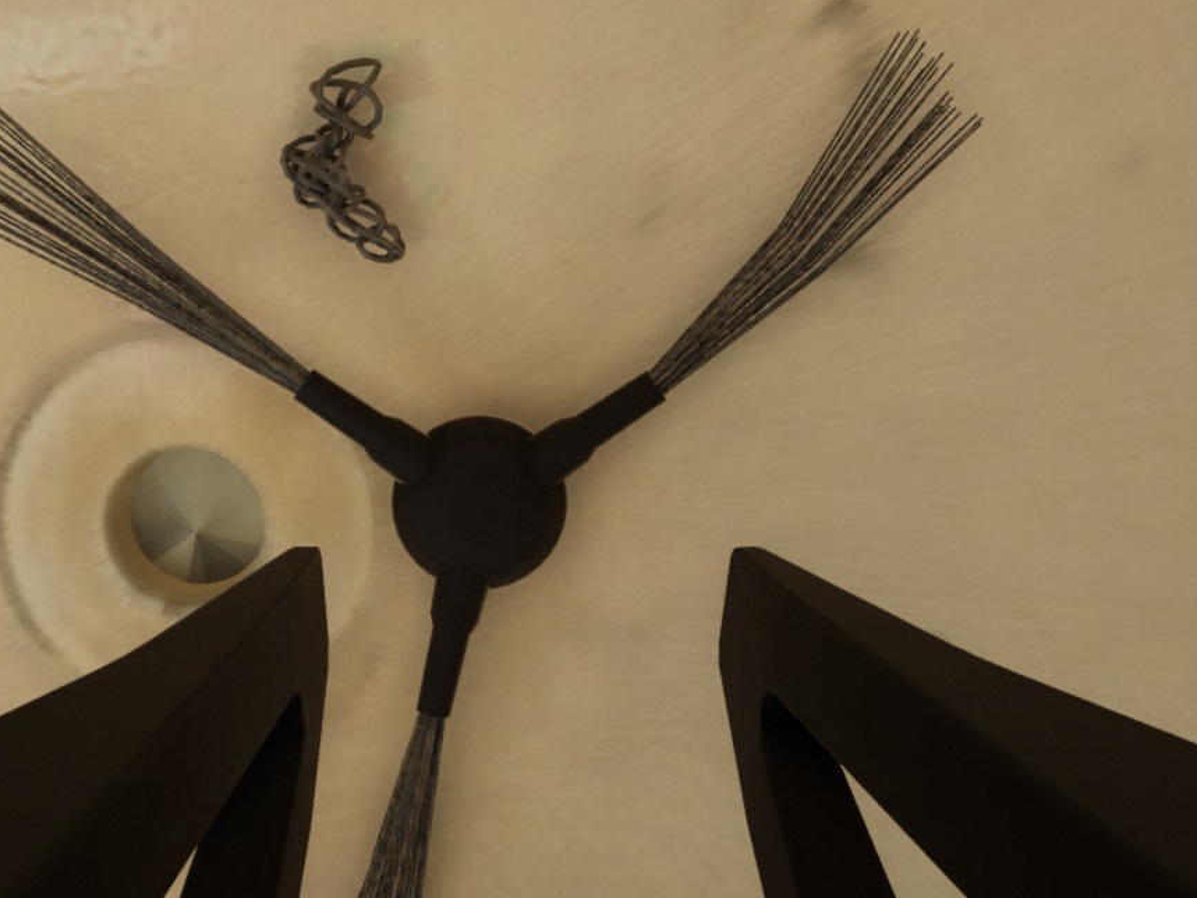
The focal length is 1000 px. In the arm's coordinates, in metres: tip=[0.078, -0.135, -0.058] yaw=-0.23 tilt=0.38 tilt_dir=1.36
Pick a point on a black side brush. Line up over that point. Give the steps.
Black side brush: at (466, 515)
Going straight down, the gripper lands at: (513, 522)
Gap right in the image ≈ -0.007 m
Gap up in the image ≈ 0.002 m
Image right, in the arm's axes = (cos(yaw), sin(yaw)) = (cos(-0.23), sin(-0.23)) = (0.974, -0.228)
Image up, in the arm's axes = (-sin(yaw), cos(yaw)) = (0.228, 0.974)
Move = gap right * image right + gap up * image up = -0.007 * (0.974, -0.228) + 0.002 * (0.228, 0.974) = (-0.006, 0.004) m
Goal = tip + move = (0.078, -0.135) + (-0.006, 0.004) = (0.072, -0.131) m
Length of the move = sqrt((-0.006)^2 + 0.004^2) = 0.007 m
Lined up to begin with (within 0.02 m)? 0.007 < 0.02, so yes
